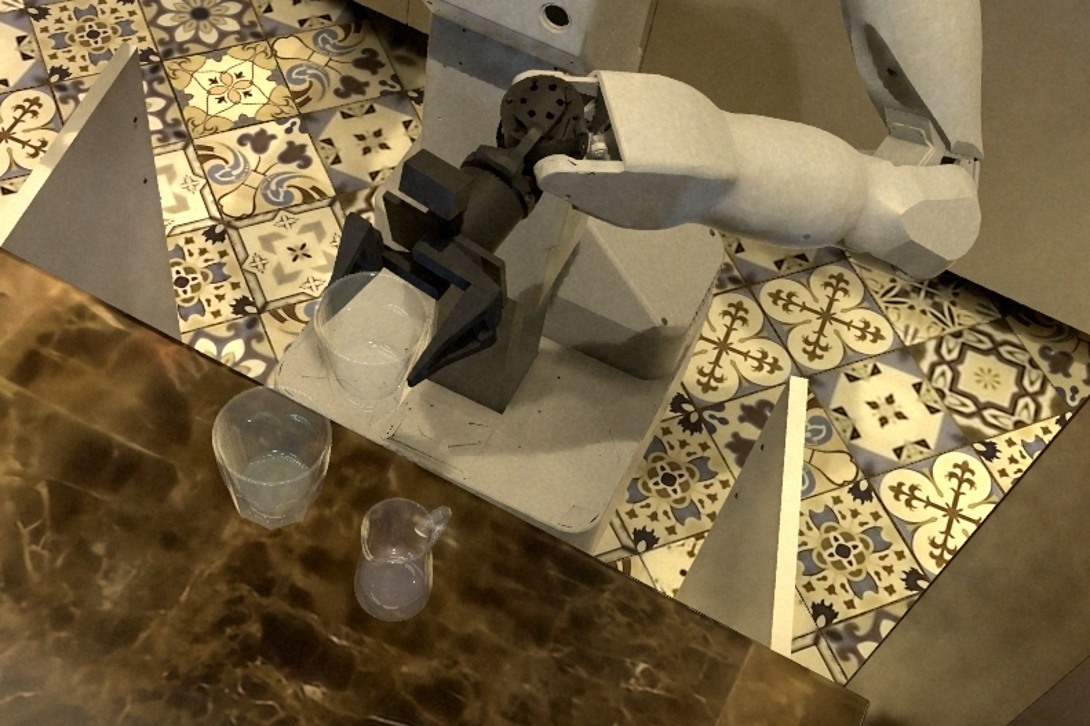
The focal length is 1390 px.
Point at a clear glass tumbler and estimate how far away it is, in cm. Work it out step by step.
Position in the image: (389, 331)
Endpoints: (365, 271), (385, 413)
Apparent size = √((385 − 365)² + (413 − 271)²) = 143 px
Real size ≈ 10.3 cm
Distance = focal length × real size ÷ apparent size = 1390 × 10.3 ÷ 143 = 100.1 cm
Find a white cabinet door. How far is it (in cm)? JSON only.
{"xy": [733, 575], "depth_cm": 146.5}
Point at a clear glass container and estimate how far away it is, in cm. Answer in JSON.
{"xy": [396, 588], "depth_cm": 91.4}
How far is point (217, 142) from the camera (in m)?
2.479
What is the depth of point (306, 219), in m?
2.403
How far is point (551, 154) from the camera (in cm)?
101.1
